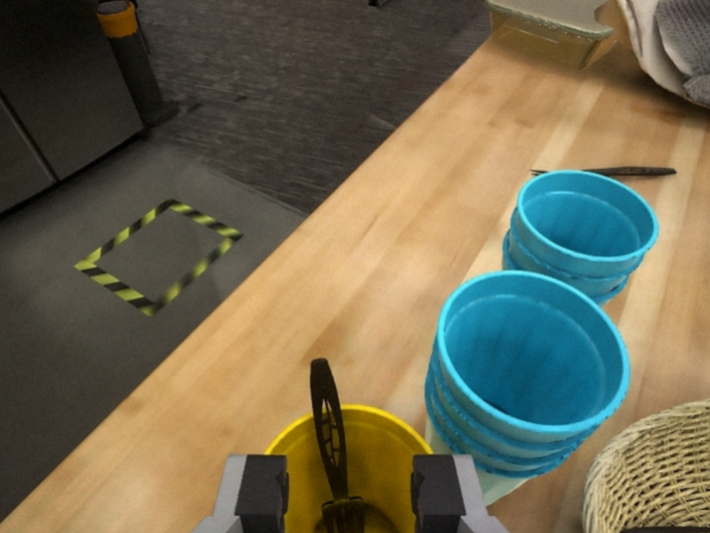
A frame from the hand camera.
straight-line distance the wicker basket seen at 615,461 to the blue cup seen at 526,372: 3.5 in
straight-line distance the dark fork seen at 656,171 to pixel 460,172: 8.6 in
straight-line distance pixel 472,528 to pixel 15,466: 63.1 in
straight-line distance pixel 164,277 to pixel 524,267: 65.2 in
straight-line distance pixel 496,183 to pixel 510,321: 12.4 in
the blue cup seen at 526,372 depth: 10.0 in
